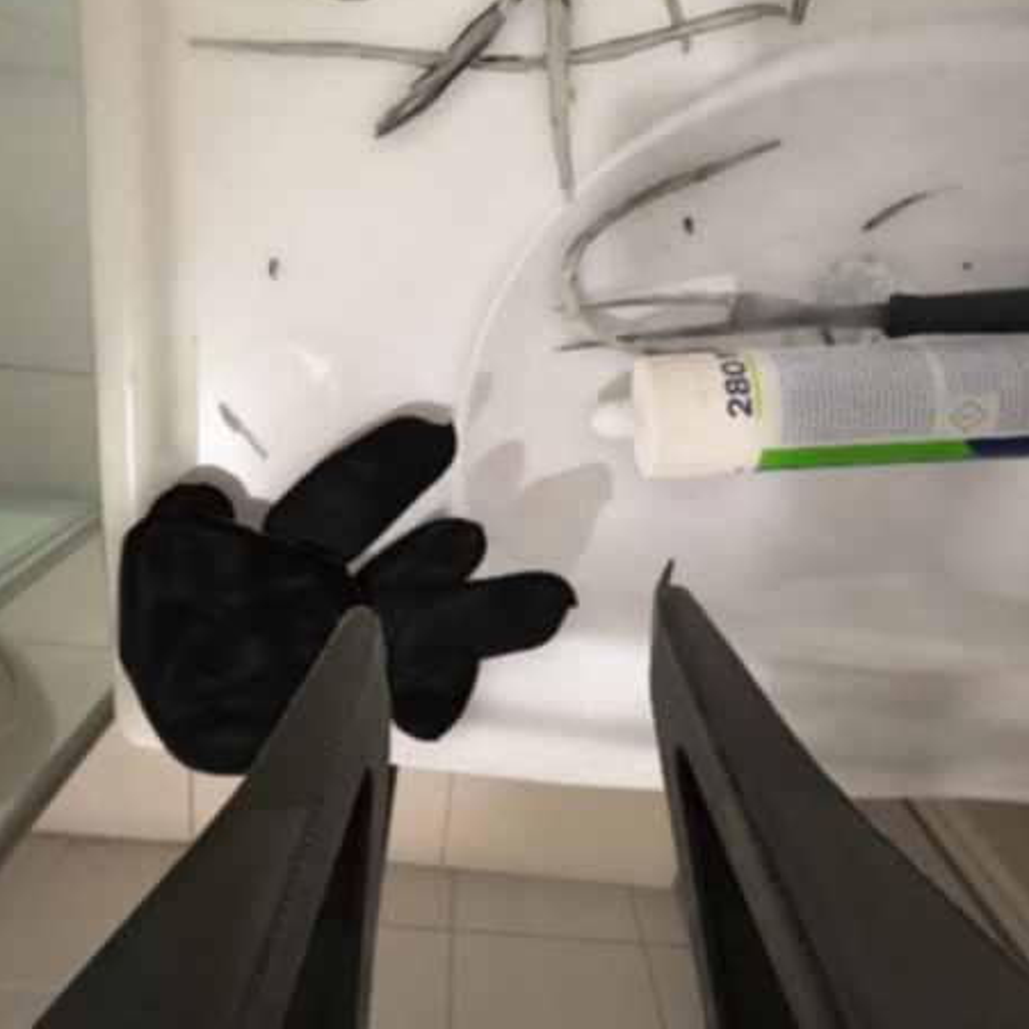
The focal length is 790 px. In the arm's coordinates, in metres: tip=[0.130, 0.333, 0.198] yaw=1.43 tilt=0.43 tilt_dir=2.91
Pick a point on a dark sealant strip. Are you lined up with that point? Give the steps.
Dark sealant strip: pixel (407, 112)
Where the gripper would land: (488, 371)
Gap right in the picture ≈ -0.020 m
Gap up in the picture ≈ 0.083 m
Picture right, in the arm's axes = (cos(yaw), sin(yaw)) = (cos(1.43), sin(1.43)) = (0.140, 0.990)
Picture up, in the arm's axes = (-sin(yaw), cos(yaw)) = (-0.990, 0.140)
Move = gap right × picture right + gap up × picture up = -0.020 × (0.140, 0.990) + 0.083 × (-0.990, 0.140) = (-0.085, -0.008) m
Goal = tip + move = (0.130, 0.333) + (-0.085, -0.008) = (0.045, 0.325) m
Distance to move = √((-0.085)² + (-0.008)²) = 0.085 m
Lined up (within 0.02 m)? 0.085 ≥ 0.02, so no
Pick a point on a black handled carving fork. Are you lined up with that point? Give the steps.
Black handled carving fork: pixel (1011, 318)
Where the gripper would land: (488, 371)
Gap right in the picture ≈ 0.201 m
Gap up in the picture ≈ 0.006 m
Picture right, in the arm's axes = (cos(yaw), sin(yaw)) = (cos(1.43), sin(1.43)) = (0.140, 0.990)
Picture up, in the arm's axes = (-sin(yaw), cos(yaw)) = (-0.990, 0.140)
Move = gap right × picture right + gap up × picture up = 0.201 × (0.140, 0.990) + 0.006 × (-0.990, 0.140) = (0.022, 0.200) m
Goal = tip + move = (0.130, 0.333) + (0.022, 0.200) = (0.152, 0.533) m
Distance to move = √(0.022² + 0.200²) = 0.201 m
Lined up (within 0.02 m)? 0.201 ≥ 0.02, so no
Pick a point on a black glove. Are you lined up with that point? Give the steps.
Black glove: pixel (231, 598)
Where the gripper would land: (488, 371)
Gap right in the picture ≈ -0.086 m
Gap up in the picture ≈ -0.059 m
Picture right, in the arm's axes = (cos(yaw), sin(yaw)) = (cos(1.43), sin(1.43)) = (0.140, 0.990)
Picture up, in the arm's axes = (-sin(yaw), cos(yaw)) = (-0.990, 0.140)
Move = gap right × picture right + gap up × picture up = -0.086 × (0.140, 0.990) + (-0.059) × (-0.990, 0.140) = (0.046, -0.093) m
Goal = tip + move = (0.130, 0.333) + (0.046, -0.093) = (0.176, 0.240) m
Distance to move = √(0.046² + (-0.093)²) = 0.104 m
Lined up (within 0.02 m)? 0.104 ≥ 0.02, so no
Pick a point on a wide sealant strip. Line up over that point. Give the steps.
Wide sealant strip: pixel (560, 55)
Where the gripper would land: (488, 371)
Gap right in the picture ≈ 0.025 m
Gap up in the picture ≈ 0.095 m
Picture right, in the arm's axes = (cos(yaw), sin(yaw)) = (cos(1.43), sin(1.43)) = (0.140, 0.990)
Picture up, in the arm's axes = (-sin(yaw), cos(yaw)) = (-0.990, 0.140)
Move = gap right × picture right + gap up × picture up = 0.025 × (0.140, 0.990) + 0.095 × (-0.990, 0.140) = (-0.091, 0.038) m
Goal = tip + move = (0.130, 0.333) + (-0.091, 0.038) = (0.039, 0.371) m
Distance to move = √((-0.091)² + 0.038²) = 0.099 m
Lined up before moving (within 0.02 m)? 0.099 ≥ 0.02, so no
